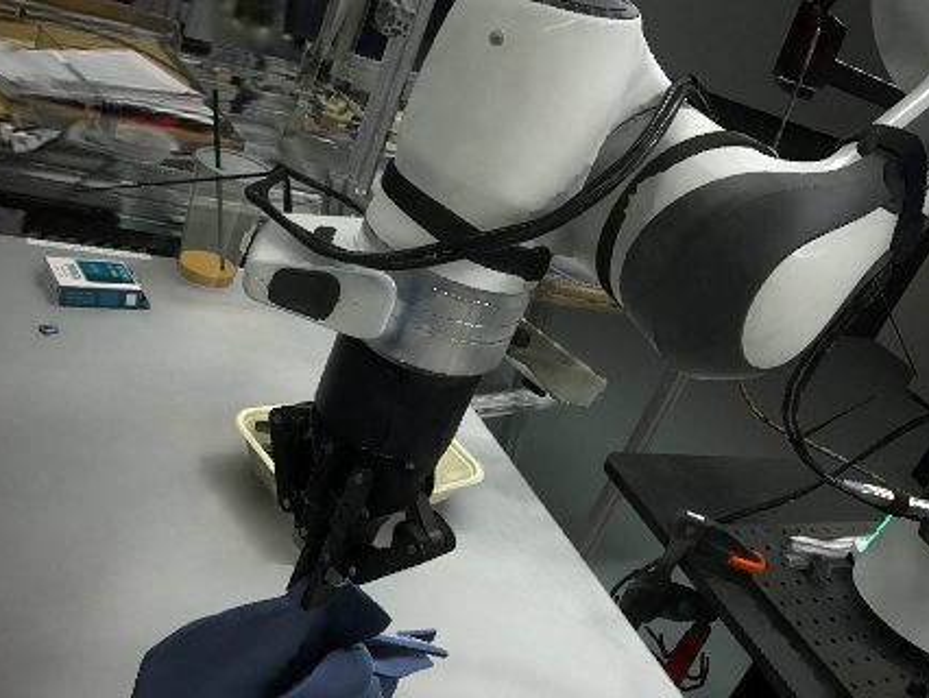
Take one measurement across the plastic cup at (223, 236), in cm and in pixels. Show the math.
Actual size: about 7.7 cm
Endpoints: (183, 229), (250, 241)
Size in pixels = sqrt((250 - 183)^2 + (241 - 229)^2) = 68 px
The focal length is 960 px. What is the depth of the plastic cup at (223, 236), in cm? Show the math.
Distance from the camera = focal length * actual size / size in pixels = 960 * 7.7 / 68 = 108.7 cm
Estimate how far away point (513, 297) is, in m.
0.440
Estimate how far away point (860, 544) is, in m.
1.031
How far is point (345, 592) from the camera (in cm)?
58.0
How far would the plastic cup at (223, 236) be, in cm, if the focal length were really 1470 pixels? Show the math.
Distance from the camera = focal length * actual size / size in pixels = 1470 * 7.7 / 68 = 166.5 cm
